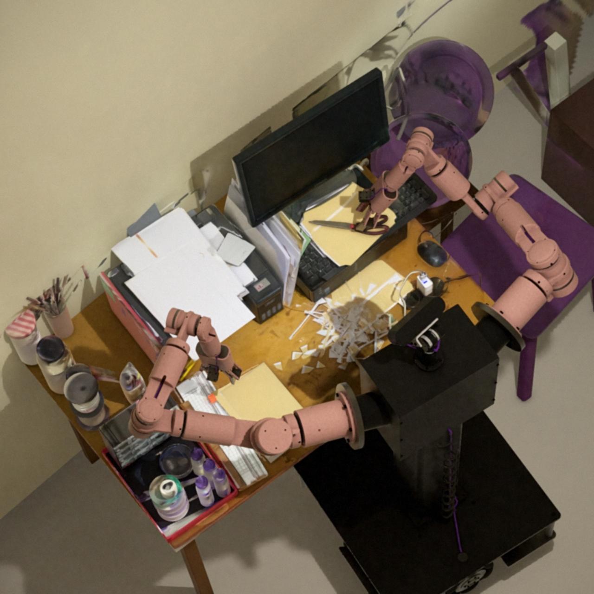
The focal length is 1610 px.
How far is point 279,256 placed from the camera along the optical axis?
14.385 ft

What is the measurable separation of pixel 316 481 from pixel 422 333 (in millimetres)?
1079

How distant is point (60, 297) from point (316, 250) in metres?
0.714

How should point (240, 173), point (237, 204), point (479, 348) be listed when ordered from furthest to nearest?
point (237, 204)
point (240, 173)
point (479, 348)

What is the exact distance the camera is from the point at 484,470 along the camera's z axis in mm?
4711

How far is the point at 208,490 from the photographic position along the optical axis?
4.170 meters

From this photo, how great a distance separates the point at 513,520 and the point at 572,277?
2.922 ft

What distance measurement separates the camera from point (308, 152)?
14.161 ft

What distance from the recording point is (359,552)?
15.155ft

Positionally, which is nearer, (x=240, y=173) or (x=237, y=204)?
(x=240, y=173)

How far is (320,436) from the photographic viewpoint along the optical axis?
3.905 m

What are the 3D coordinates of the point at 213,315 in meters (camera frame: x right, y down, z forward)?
(-0.224, 0.049, 4.334)

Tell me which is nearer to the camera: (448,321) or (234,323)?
(448,321)

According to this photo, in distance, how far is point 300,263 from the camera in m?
4.455

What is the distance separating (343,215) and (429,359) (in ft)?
2.477

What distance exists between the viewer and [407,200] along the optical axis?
4.536 m

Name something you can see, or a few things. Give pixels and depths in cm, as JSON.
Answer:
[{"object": "glue bottle", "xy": [203, 494], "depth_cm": 418.0}, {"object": "red paper pack", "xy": [117, 303], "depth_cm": 438.5}, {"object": "cylinder", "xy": [84, 399], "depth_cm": 423.0}, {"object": "black monitor", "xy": [356, 129], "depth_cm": 437.8}, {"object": "white paper", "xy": [135, 248], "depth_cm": 444.6}, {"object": "light grey square", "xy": [236, 249], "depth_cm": 443.3}]

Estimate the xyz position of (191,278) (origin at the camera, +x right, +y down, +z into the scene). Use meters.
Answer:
(-0.288, -0.050, 4.390)
